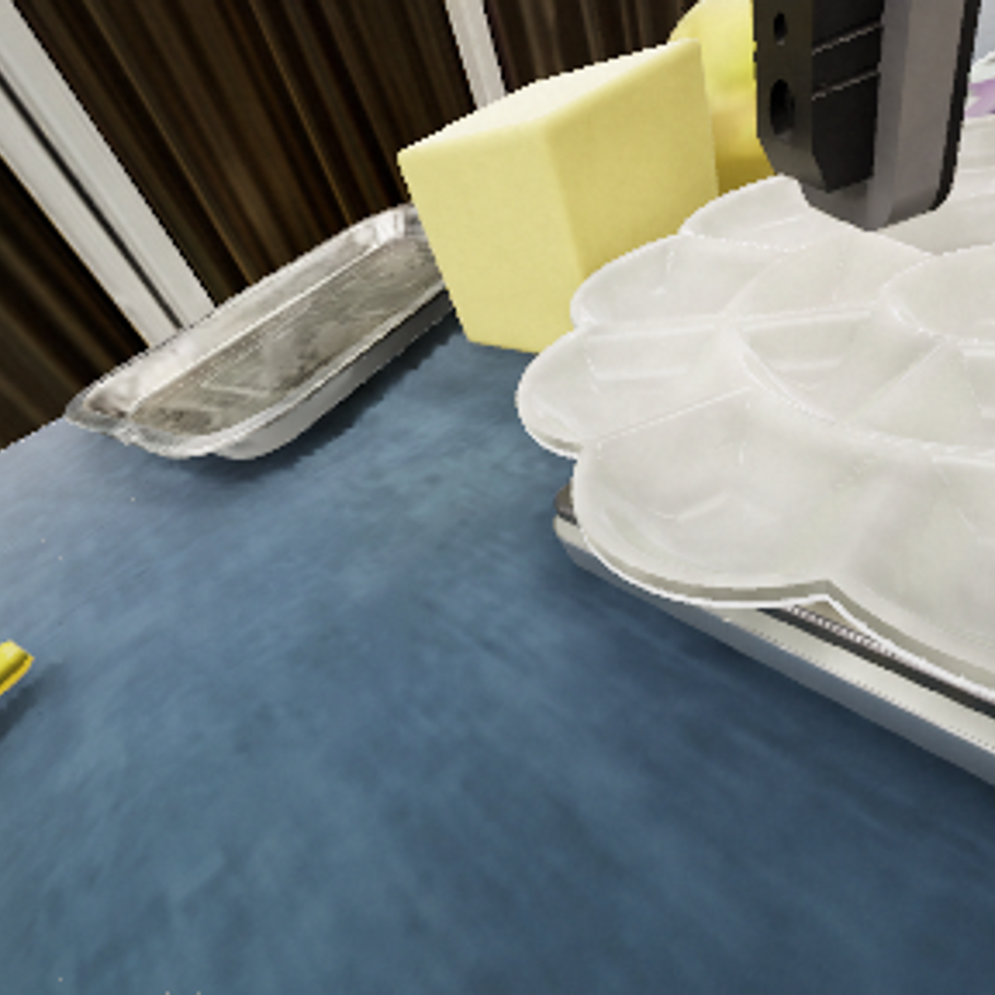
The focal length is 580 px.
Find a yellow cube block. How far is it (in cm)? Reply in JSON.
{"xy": [519, 188], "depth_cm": 15.8}
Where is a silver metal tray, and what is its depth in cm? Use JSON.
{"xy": [392, 291], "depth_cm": 30.9}
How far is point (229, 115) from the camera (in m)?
0.452
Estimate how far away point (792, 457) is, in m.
0.090
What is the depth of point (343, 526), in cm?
16.1
